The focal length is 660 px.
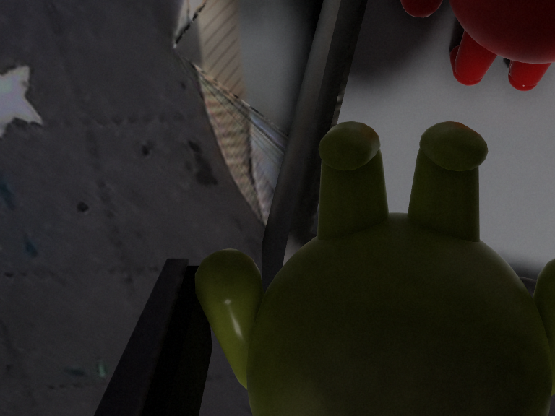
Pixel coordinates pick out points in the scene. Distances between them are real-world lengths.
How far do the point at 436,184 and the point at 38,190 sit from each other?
0.536 feet

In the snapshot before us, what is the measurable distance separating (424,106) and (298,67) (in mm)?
42

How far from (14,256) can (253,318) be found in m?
0.159

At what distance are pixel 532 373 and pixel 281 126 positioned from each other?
0.135 m

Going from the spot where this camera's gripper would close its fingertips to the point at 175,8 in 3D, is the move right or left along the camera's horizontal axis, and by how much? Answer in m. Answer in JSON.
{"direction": "left", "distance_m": 0.050}

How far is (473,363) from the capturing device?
0.086 metres

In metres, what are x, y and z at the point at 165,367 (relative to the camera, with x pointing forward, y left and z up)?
(0.092, 0.015, -0.022)

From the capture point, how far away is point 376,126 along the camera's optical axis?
0.682 feet

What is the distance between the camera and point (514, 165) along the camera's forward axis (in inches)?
8.46

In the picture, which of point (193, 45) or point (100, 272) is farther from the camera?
point (100, 272)

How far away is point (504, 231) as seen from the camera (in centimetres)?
22.8

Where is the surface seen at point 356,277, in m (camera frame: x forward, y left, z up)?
(0.093, -0.011, -0.010)

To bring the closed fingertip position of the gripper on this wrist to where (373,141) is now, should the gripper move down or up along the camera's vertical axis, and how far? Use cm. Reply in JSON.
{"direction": "up", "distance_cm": 2.8}

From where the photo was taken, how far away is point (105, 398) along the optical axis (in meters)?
0.086

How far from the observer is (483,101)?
8.01 inches

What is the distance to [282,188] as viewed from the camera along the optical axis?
198 mm

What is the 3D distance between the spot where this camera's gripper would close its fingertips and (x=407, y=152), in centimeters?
10.3

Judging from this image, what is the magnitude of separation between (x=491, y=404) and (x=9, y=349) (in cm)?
22.0

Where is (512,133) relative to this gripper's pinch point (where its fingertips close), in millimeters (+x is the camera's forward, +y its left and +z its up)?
(91, -56, 42)

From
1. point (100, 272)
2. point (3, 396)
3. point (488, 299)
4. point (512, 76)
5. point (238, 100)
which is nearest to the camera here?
point (488, 299)

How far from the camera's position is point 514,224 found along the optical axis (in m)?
0.226

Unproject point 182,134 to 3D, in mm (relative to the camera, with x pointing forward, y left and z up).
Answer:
(214, 31, 24)

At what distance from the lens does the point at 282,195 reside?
19.4 centimetres

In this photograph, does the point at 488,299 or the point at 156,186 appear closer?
the point at 488,299

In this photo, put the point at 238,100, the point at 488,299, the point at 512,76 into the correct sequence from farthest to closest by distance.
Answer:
the point at 238,100, the point at 512,76, the point at 488,299

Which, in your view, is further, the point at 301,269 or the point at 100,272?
the point at 100,272

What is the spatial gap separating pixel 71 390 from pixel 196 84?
142mm
